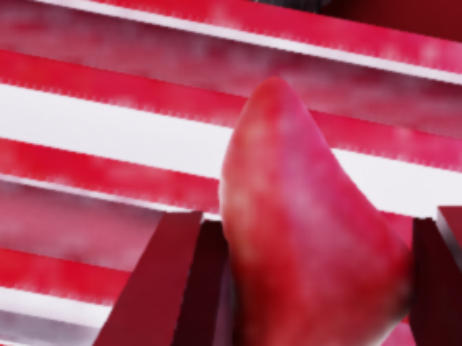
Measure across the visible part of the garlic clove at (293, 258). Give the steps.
Actual span ≈ 1.8 cm
Edges: (229, 262), (412, 252)
Span in the image = √((412 − 229)² + (262 − 252)²) = 183 px
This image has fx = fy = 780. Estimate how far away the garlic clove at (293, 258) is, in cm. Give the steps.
Depth = focal length × actual span / span in the image = 780 × 1.8 / 183 = 7.7 cm
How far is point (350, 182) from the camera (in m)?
0.074
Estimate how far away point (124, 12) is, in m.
0.138
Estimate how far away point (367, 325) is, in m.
0.074
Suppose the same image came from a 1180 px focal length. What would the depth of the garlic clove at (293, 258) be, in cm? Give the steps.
Depth = focal length × actual span / span in the image = 1180 × 1.8 / 183 = 11.6 cm
